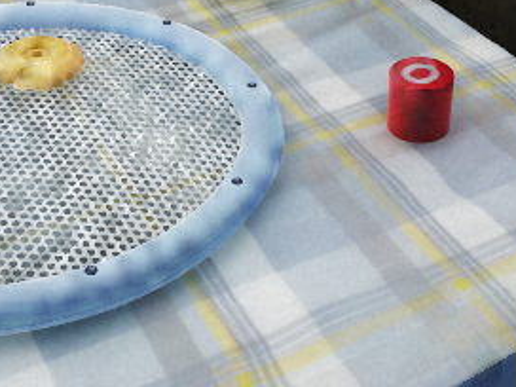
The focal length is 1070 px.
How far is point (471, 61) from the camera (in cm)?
54.7
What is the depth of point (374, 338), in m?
0.38
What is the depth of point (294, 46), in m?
0.56
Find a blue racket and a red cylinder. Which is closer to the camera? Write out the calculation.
Blue racket: at (131, 266), depth ≈ 38.2 cm
Red cylinder: at (406, 109), depth ≈ 47.5 cm
Depths: 38.2 < 47.5
Closer: blue racket
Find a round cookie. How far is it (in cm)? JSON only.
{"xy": [27, 61], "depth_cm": 49.2}
